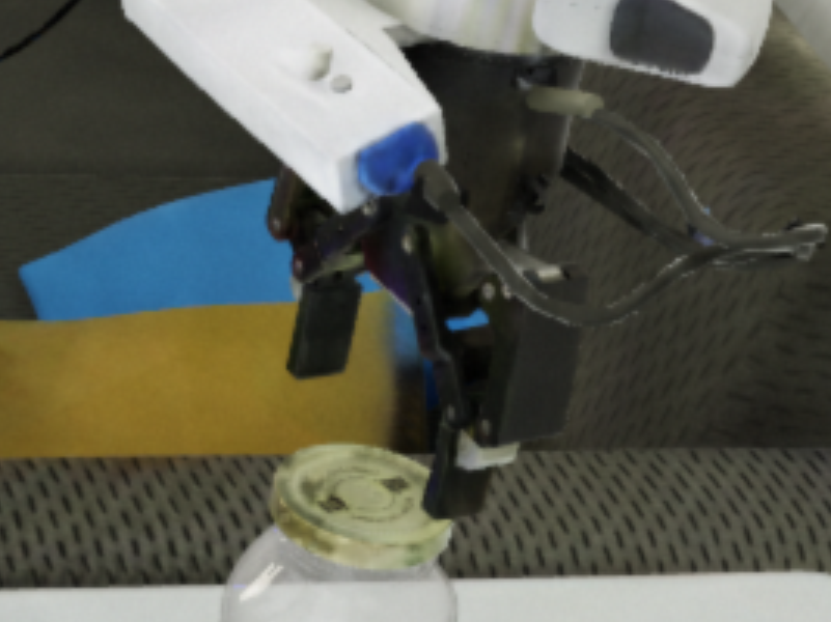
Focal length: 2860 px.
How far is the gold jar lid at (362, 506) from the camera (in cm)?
100.0
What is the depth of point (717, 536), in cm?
145.6
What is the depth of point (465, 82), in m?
0.884
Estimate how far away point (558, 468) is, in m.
1.488
